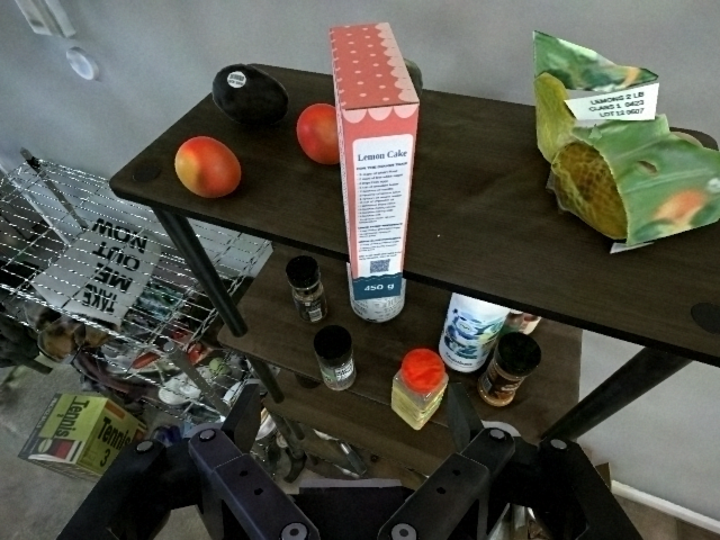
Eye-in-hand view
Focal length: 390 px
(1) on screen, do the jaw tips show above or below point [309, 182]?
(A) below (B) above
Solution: (A)
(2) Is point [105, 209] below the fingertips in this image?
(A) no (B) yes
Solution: (A)
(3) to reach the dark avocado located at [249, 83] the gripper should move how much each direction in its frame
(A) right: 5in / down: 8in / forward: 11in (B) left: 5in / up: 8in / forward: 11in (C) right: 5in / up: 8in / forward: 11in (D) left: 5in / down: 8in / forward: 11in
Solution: (B)
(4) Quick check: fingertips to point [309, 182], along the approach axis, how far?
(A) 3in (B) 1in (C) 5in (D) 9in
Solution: (D)
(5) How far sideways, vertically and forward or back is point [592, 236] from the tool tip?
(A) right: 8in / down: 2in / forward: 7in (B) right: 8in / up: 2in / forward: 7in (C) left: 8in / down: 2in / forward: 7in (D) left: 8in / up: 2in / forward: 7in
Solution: (B)
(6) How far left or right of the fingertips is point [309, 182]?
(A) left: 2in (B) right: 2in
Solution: (A)
